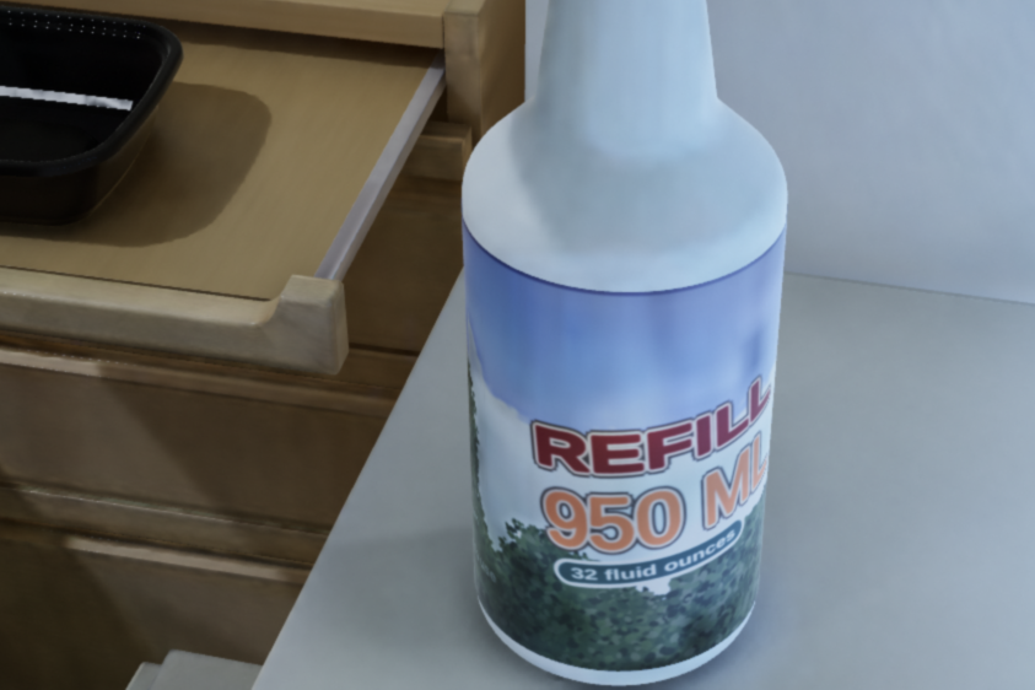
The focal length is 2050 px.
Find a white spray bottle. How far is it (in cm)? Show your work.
Pixel: (653, 348)
Edges: (466, 333), (778, 333)
Apparent span = 778 - 466 = 312 px
Real span ≈ 8.3 cm
Depth = focal length × real span / apparent span = 2050 × 8.3 / 312 = 54.5 cm
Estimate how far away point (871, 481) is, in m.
0.67
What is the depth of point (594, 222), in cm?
50.5
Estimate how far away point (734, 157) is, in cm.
52.0
